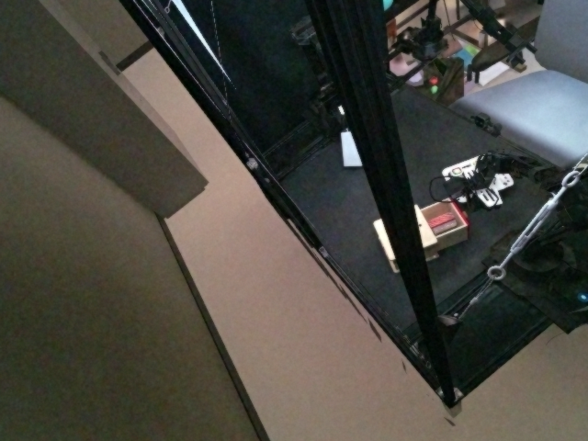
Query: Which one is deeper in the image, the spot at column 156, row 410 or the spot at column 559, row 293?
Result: the spot at column 156, row 410
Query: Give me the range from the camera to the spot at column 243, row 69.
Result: ~1.40 m
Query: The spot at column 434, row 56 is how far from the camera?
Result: ~1.59 m
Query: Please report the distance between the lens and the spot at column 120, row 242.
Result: ~1.90 m
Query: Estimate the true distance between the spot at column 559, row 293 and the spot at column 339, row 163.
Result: ~0.87 m
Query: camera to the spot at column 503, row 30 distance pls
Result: ~1.24 m
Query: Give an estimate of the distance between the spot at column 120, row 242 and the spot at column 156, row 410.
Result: ~0.97 m
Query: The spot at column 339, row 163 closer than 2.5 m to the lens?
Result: yes
